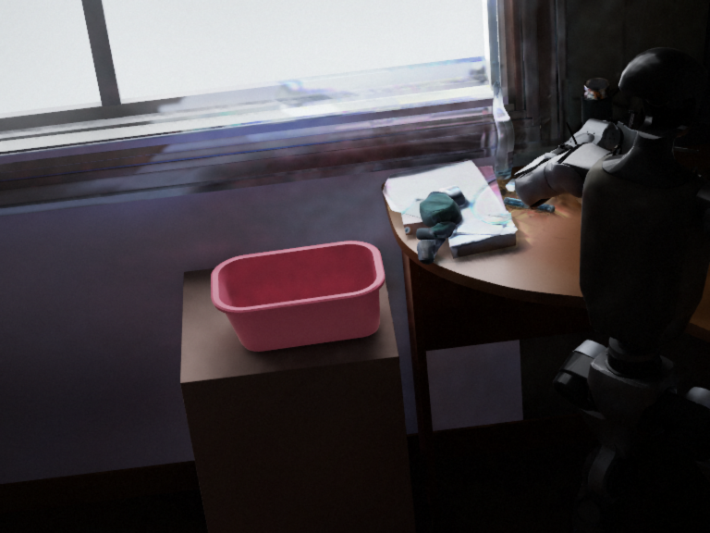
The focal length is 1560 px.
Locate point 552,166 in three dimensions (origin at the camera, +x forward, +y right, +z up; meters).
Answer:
(2.652, 0.335, 0.170)

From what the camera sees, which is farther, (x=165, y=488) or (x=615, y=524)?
(x=165, y=488)

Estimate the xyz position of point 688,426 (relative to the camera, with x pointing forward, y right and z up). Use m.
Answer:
(2.601, 0.555, -0.266)

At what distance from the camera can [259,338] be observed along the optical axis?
299.4 centimetres

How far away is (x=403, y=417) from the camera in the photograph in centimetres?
305.0

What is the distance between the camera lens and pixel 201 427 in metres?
3.024

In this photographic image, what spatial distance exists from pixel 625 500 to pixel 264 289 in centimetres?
82.2

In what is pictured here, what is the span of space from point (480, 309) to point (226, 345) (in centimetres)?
62.9

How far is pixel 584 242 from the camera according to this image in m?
2.573

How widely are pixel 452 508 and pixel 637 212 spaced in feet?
3.985

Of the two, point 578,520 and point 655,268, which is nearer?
point 655,268

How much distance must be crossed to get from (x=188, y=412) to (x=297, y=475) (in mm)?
266

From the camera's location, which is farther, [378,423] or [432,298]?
[432,298]

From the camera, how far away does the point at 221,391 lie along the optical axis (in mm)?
2985

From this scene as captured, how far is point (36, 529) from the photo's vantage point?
3560 mm

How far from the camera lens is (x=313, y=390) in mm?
3000

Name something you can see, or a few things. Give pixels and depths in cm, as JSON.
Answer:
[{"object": "pink plastic basin", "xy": [306, 277], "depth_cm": 312.0}]

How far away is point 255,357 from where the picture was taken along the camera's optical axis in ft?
9.891
